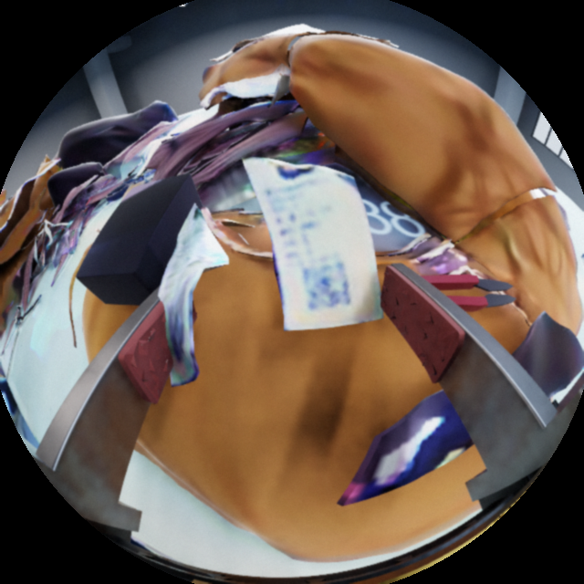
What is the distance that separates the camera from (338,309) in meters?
0.080

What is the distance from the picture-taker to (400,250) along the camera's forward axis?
0.146 m

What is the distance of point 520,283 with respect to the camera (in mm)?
104

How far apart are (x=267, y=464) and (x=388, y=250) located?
16.1 cm

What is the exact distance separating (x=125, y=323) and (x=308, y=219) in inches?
2.61

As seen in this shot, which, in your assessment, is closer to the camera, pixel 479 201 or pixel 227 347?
pixel 227 347

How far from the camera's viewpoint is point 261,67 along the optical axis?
5.57 inches

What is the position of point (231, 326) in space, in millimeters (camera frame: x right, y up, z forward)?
(-29, -16, 97)

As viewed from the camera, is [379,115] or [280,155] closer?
[379,115]

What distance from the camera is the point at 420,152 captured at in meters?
0.127

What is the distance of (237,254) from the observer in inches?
4.63

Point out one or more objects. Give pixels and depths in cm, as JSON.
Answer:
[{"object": "white label", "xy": [323, 217], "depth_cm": 7.1}, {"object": "red-handled snips", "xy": [486, 285], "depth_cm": 9.0}, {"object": "dark purple strip", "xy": [425, 430], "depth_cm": 5.3}]

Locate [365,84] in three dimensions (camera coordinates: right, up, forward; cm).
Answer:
(5.6, 15.8, 9.9)

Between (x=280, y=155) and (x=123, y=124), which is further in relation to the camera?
(x=123, y=124)

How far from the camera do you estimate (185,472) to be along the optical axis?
2.91 inches

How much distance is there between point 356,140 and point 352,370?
0.173 meters

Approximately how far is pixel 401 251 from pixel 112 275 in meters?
0.180

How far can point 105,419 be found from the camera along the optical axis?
0.077 ft
